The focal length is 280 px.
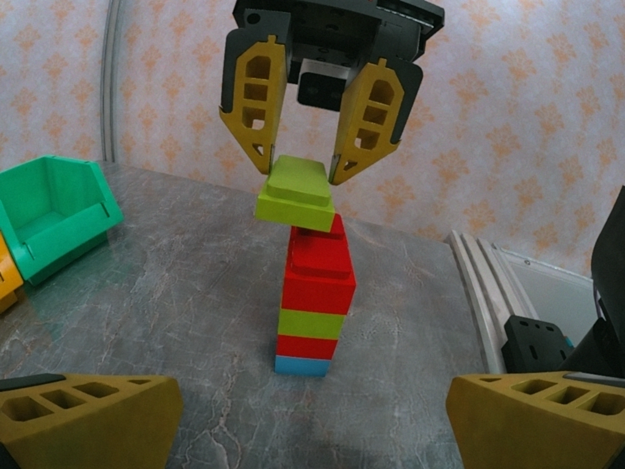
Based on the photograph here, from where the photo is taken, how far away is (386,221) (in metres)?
0.427

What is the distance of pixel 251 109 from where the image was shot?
11.3 cm

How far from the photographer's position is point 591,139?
0.851 ft

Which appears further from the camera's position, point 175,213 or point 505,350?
point 175,213

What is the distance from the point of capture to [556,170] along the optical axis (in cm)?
30.5

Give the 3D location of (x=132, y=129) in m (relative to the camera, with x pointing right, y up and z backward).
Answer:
(-0.394, 0.228, -0.481)

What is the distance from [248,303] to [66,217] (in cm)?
27.3

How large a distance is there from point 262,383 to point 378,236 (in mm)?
237

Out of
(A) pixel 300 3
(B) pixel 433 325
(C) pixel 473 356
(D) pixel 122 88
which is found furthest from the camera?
(D) pixel 122 88

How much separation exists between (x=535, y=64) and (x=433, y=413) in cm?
45.3

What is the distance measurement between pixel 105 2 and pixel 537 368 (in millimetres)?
875

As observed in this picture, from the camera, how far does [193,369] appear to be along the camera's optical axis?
0.141m

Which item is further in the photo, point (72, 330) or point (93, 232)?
point (93, 232)

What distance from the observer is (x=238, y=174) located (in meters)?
0.462

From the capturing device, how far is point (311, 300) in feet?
0.398

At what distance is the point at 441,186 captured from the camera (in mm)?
378

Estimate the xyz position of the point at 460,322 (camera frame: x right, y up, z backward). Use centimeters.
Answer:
(13.1, -7.8, -21.1)

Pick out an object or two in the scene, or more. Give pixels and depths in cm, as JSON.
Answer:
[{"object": "blue toy brick", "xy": [312, 369], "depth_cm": 14.9}, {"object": "green toy brick", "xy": [310, 329], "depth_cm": 13.1}, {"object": "small red toy brick", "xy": [311, 285], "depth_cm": 11.7}]
